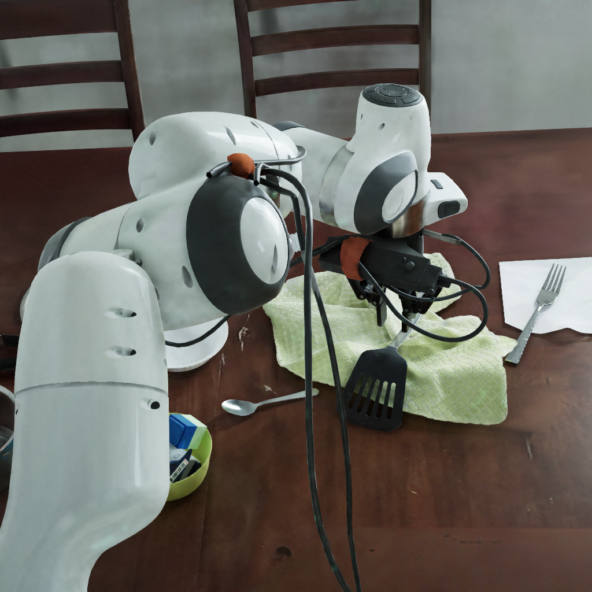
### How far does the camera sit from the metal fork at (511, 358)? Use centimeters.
152 cm

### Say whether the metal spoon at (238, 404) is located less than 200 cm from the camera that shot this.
Yes

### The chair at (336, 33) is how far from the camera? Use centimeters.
237 cm

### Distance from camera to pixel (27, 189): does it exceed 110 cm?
Yes

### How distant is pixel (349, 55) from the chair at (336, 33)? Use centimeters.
14 cm

